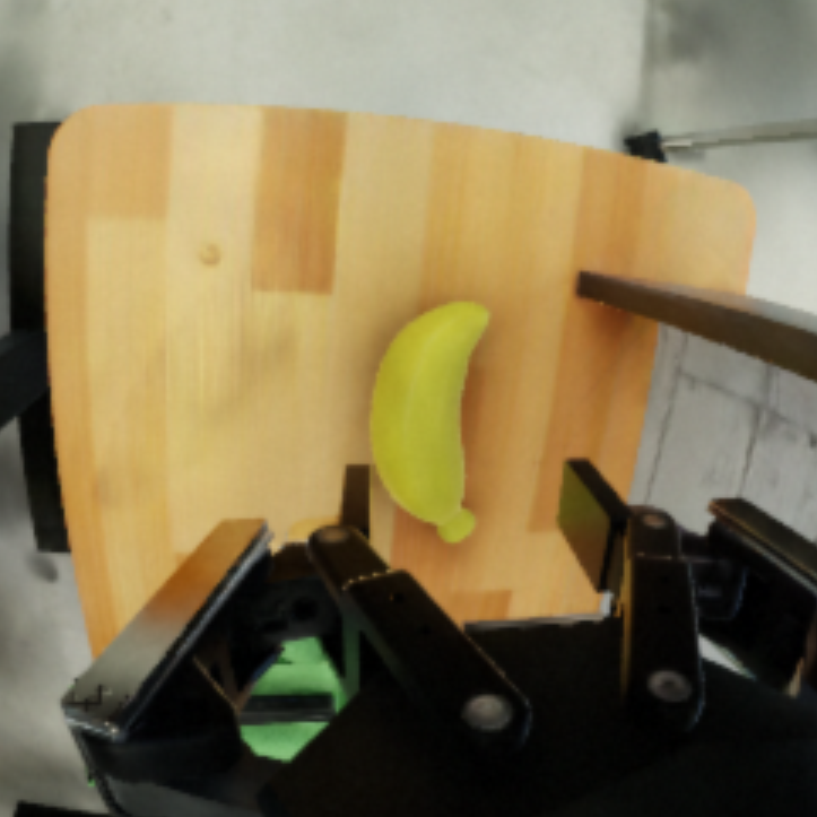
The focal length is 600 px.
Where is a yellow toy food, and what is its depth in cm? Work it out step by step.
Pixel: (415, 442)
Endpoints: (418, 518), (432, 312)
Size in the image = sqrt((432 - 418)**2 + (518 - 312)**2) = 206 px
Physical size ~ 7.3 cm
Depth = focal length * physical size / size in the image = 600 * 7.3 / 206 = 21.3 cm
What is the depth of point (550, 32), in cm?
71.9
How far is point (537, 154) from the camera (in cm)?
20.7
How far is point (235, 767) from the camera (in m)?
0.07
